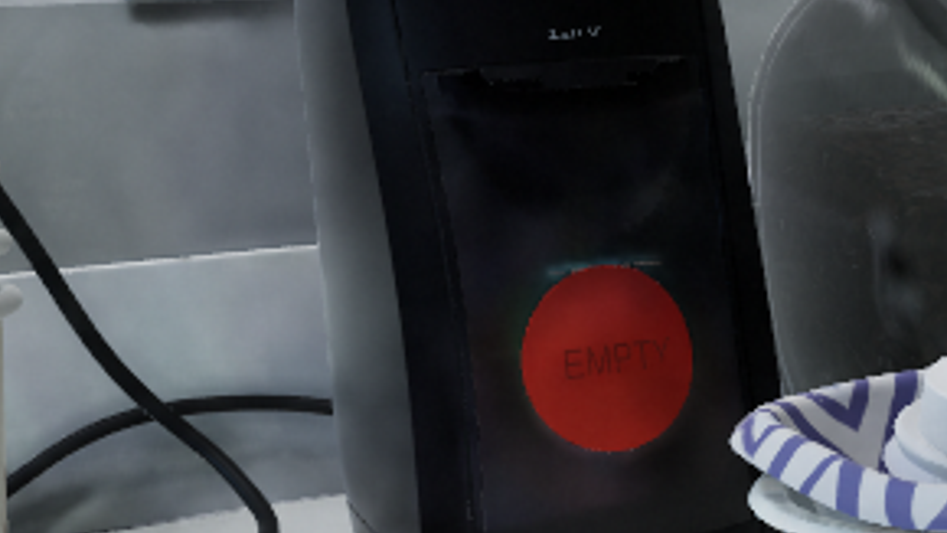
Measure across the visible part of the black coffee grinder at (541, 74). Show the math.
Actual span ≈ 13.1 cm
Endpoints: (304, 98), (727, 56)
Apparent span = sqrt((727 - 304)^2 + (98 - 56)^2) = 425 px
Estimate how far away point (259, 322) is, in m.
0.559
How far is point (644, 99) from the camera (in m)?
0.408
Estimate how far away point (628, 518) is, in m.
0.392
